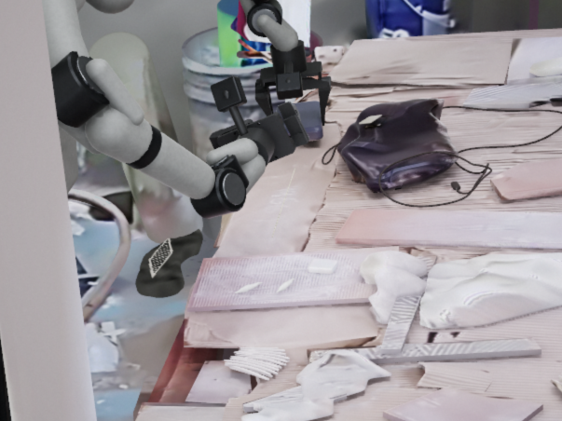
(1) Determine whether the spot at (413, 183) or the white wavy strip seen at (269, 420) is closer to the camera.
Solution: the white wavy strip seen at (269, 420)
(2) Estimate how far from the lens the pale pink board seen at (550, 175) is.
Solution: about 4.32 m
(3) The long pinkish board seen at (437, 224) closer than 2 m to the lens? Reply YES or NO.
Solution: NO
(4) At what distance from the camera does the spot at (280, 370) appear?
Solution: about 3.90 m
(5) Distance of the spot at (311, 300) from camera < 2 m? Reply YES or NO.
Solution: NO
